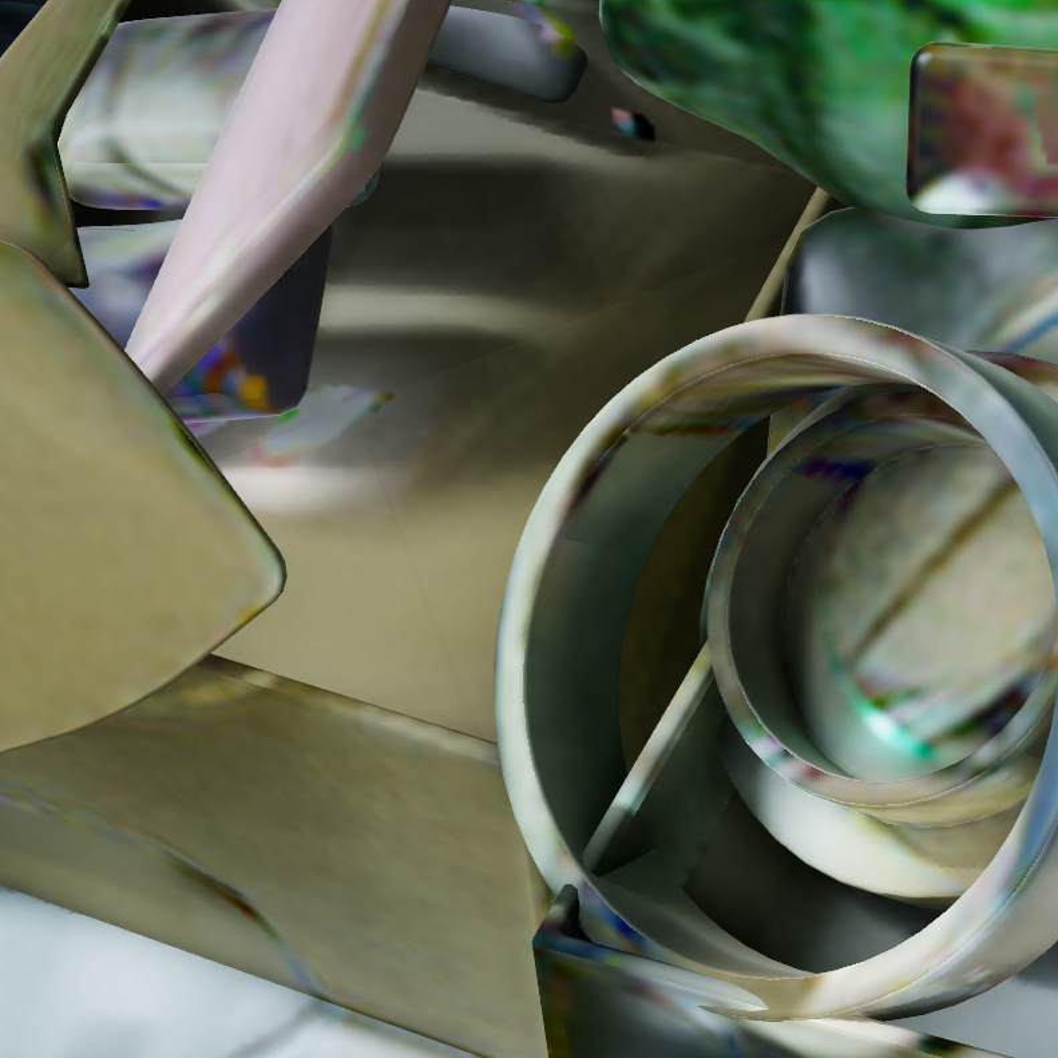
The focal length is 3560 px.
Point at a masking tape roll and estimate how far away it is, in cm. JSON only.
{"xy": [732, 387], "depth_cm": 41.1}
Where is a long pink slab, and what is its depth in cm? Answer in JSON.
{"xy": [341, 123], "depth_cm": 46.3}
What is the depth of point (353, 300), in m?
0.519
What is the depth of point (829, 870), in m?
0.421
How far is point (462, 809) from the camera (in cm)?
44.0
